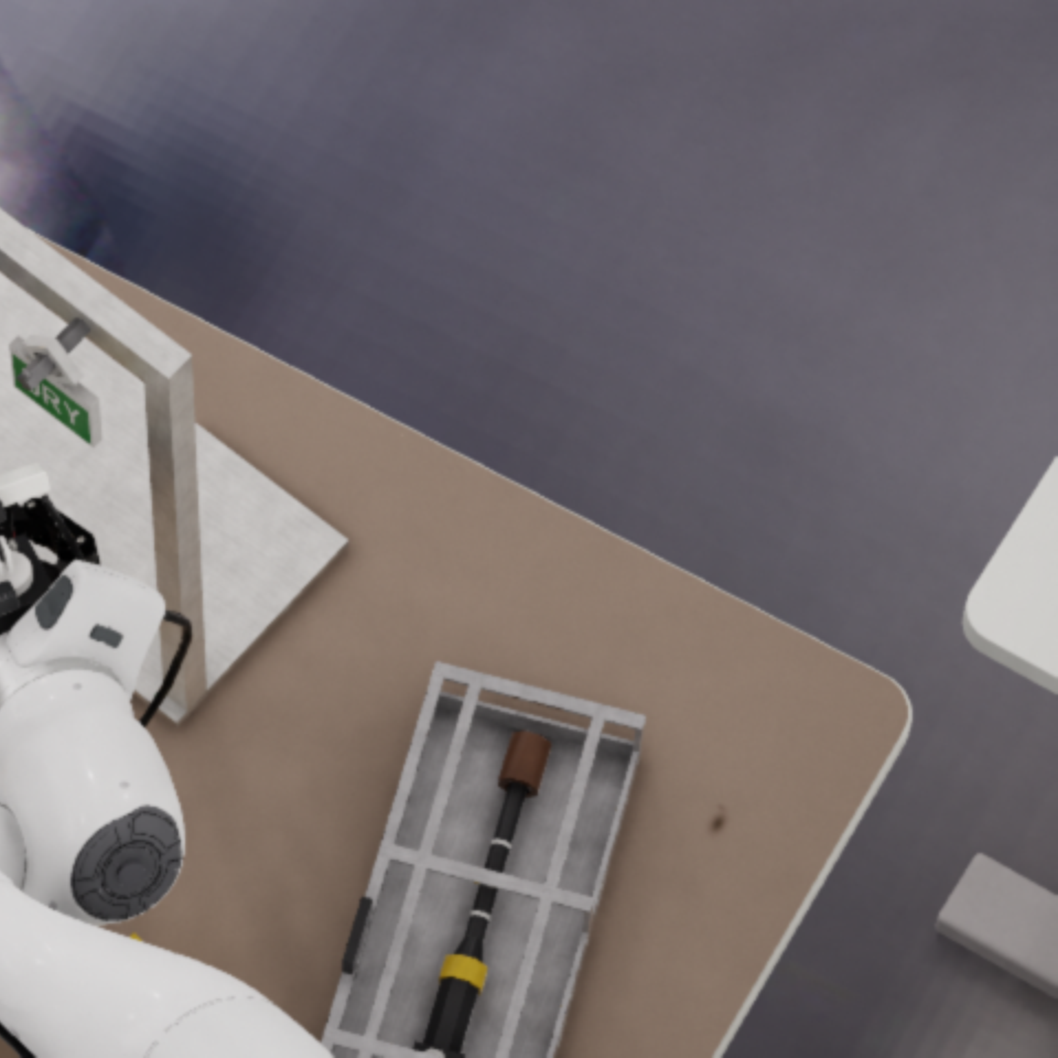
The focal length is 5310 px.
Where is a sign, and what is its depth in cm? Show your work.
Pixel: (71, 395)
Endpoints: (10, 343), (101, 414)
Apparent size = sqrt((101 - 10)^2 + (414 - 343)^2) = 115 px
Real size ≈ 6.6 cm
Depth = focal length * real size / apparent size = 5310 * 6.6 / 115 = 304.7 cm
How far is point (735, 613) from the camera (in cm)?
342.3
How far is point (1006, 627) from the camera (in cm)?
347.0
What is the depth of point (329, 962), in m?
3.324
